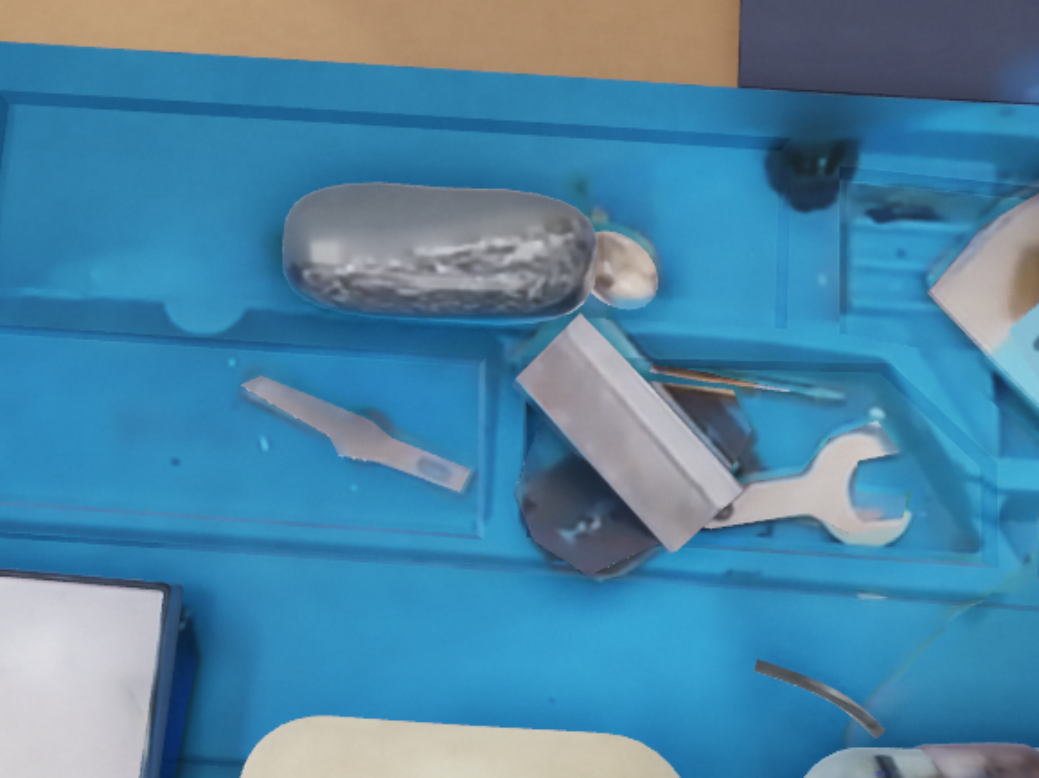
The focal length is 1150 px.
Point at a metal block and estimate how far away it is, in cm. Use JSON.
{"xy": [617, 432], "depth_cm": 18.7}
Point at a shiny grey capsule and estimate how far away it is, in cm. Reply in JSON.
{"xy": [493, 270], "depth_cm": 18.4}
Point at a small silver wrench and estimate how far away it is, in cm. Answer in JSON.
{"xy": [825, 491], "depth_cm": 19.4}
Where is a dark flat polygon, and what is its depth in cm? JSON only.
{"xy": [597, 525], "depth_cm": 19.0}
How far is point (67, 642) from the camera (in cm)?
19.0
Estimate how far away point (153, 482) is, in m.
0.197
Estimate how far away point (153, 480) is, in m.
0.197
